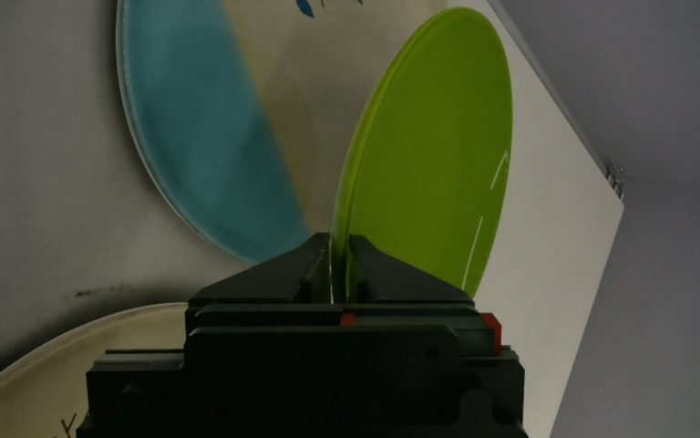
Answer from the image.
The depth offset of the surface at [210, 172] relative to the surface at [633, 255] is -16.8 in.
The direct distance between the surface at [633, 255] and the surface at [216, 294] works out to 26.2 in.
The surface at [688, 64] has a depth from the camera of 18.3 in.
